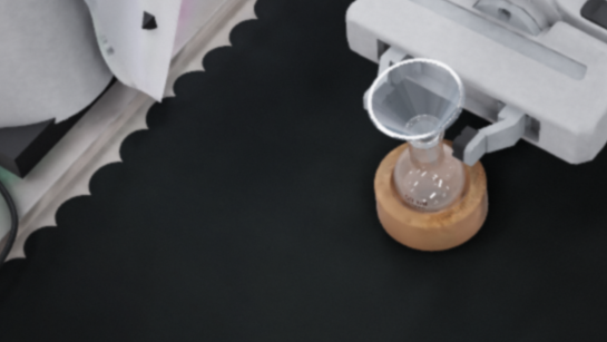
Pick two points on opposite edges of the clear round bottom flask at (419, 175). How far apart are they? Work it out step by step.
True size ≈ 5.0 cm
Edge pixels: (394, 182), (463, 165)
Size in the image = √((463 − 394)² + (182 − 165)²) = 71 px
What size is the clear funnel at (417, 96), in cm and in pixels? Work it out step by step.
True size ≈ 6.4 cm
Edge pixels: (382, 132), (448, 66)
Size in the image = √((448 − 382)² + (132 − 66)²) = 93 px
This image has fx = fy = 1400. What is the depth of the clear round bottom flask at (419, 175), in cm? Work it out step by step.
Distance = focal length × true size ÷ size in the image = 1400 × 5.0 ÷ 71 = 98.6 cm
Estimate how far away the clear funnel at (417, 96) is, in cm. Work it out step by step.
Distance = focal length × true size ÷ size in the image = 1400 × 6.4 ÷ 93 = 96.3 cm
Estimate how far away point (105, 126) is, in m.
1.108
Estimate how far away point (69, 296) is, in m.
1.021
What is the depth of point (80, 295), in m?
1.020
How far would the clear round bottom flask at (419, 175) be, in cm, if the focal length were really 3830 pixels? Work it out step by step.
Distance = focal length × true size ÷ size in the image = 3830 × 5.0 ÷ 71 = 269.7 cm
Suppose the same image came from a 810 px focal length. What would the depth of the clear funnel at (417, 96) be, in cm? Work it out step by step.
Distance = focal length × true size ÷ size in the image = 810 × 6.4 ÷ 93 = 55.7 cm
